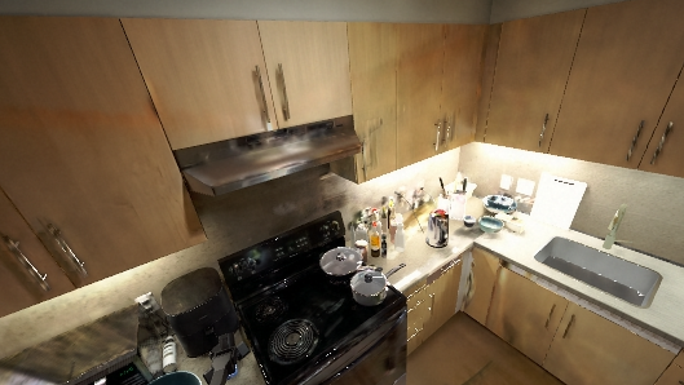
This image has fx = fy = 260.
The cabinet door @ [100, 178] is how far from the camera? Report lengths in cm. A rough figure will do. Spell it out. eighty-six centimetres
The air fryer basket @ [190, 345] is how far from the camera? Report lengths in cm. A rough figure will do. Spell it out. one hundred twenty-two centimetres
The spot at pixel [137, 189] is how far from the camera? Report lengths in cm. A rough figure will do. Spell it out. ninety-two centimetres
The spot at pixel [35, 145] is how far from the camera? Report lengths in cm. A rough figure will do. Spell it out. seventy-six centimetres
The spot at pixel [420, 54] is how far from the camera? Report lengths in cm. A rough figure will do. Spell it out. one hundred forty-four centimetres
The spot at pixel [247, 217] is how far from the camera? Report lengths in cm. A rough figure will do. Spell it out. one hundred forty-eight centimetres
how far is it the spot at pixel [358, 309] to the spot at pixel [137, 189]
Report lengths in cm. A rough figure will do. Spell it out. one hundred nine centimetres
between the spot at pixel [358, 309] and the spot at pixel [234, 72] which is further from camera the spot at pixel [358, 309]
